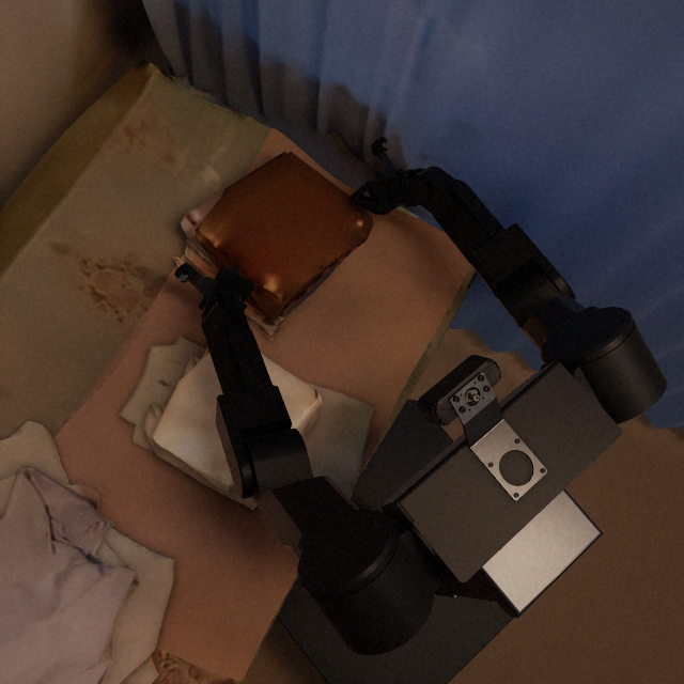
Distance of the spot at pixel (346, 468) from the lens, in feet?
Roughly 5 feet

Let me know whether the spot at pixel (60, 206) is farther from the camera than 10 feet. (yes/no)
No

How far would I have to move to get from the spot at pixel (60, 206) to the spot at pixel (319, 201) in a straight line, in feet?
Roughly 2 feet

